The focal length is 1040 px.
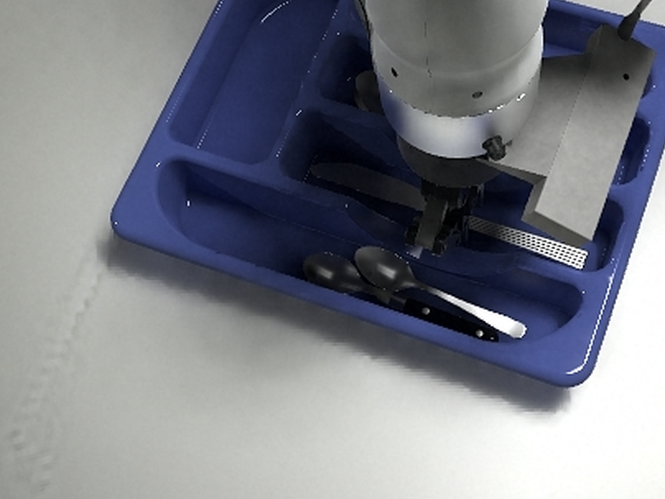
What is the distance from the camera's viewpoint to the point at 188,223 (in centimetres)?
77.1

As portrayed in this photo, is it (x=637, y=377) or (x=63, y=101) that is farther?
(x=63, y=101)

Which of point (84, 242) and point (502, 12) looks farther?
point (84, 242)

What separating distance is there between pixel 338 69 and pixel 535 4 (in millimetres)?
338

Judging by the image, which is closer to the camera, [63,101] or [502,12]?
[502,12]

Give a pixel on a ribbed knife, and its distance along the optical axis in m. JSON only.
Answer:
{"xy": [367, 183], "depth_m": 0.763}

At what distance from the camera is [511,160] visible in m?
0.562

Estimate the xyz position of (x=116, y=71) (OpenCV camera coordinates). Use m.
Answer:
(-0.170, -0.140, 0.832)

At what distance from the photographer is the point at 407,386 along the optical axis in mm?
707

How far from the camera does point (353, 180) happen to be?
2.511 ft

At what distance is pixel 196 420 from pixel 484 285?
0.719 ft

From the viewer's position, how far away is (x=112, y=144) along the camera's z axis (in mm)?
807

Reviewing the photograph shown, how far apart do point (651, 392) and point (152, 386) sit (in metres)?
0.341

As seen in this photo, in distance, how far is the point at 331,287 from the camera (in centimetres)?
73.6

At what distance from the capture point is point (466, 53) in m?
0.467

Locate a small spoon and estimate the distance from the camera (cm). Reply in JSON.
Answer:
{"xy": [387, 262], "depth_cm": 73.6}

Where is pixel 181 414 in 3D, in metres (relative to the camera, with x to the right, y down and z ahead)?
(-0.103, 0.113, 0.718)

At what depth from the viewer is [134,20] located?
84.9 cm

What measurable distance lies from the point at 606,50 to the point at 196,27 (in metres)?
0.375
